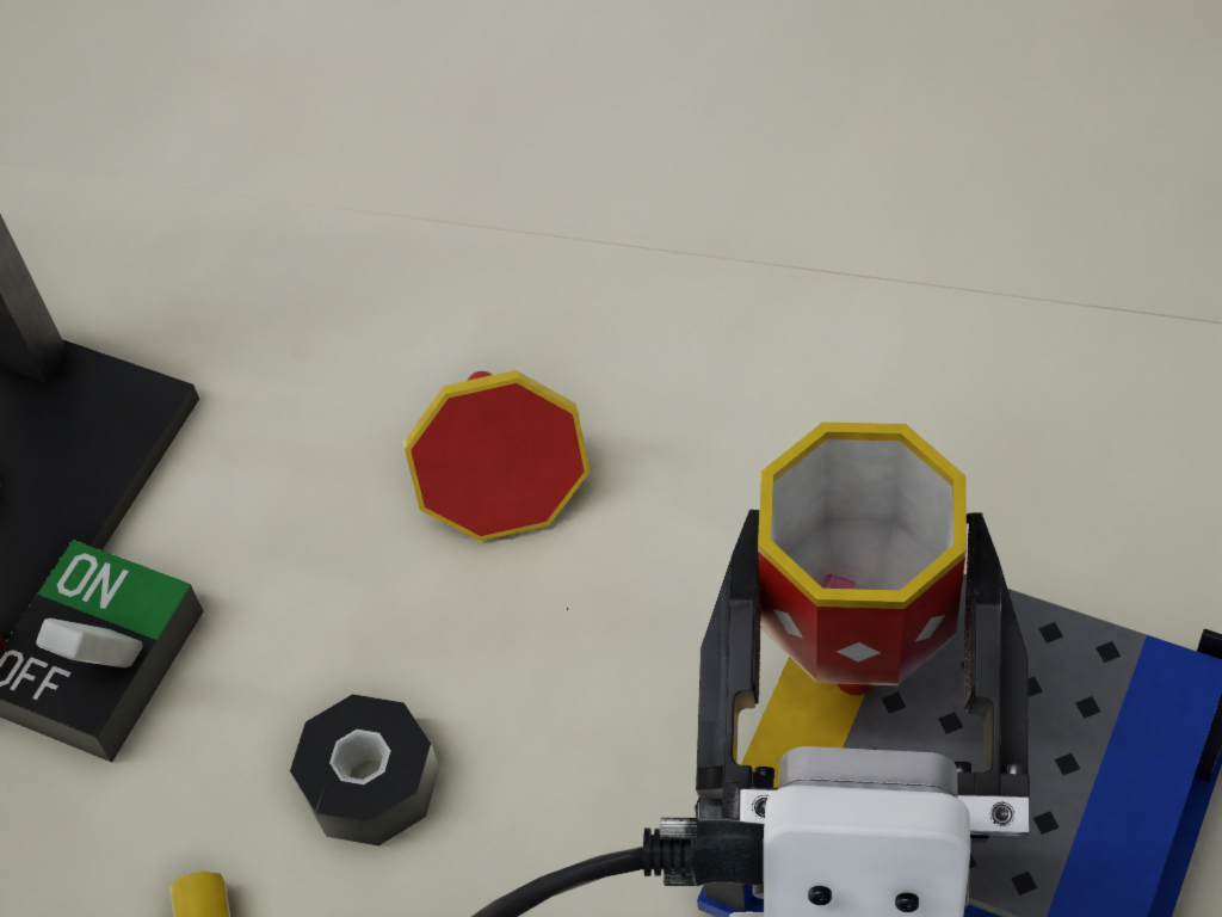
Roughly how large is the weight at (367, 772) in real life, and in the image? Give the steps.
True size ~ 4.8 cm
Opposite edges: (328, 708), (403, 830)
Size in the image = sqrt((403 - 328)**2 + (830 - 708)**2) = 143 px
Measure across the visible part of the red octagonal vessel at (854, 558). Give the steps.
True size ~ 5.4 cm
Opposite edges: (759, 556), (965, 561)
Size in the image = sqrt((965 - 759)**2 + (561 - 556)**2) = 206 px
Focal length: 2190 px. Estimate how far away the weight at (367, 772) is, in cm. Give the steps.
Distance from the camera = focal length * true size / size in the image = 2190 * 4.8 / 143 = 73.5 cm
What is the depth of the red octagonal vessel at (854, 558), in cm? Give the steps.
Distance from the camera = focal length * true size / size in the image = 2190 * 5.4 / 206 = 57.4 cm
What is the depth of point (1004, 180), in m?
0.86
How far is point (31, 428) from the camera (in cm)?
82.2
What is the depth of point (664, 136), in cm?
88.9
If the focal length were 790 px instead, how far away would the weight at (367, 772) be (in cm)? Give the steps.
Distance from the camera = focal length * true size / size in the image = 790 * 4.8 / 143 = 26.5 cm
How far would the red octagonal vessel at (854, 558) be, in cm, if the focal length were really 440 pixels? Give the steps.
Distance from the camera = focal length * true size / size in the image = 440 * 5.4 / 206 = 11.5 cm
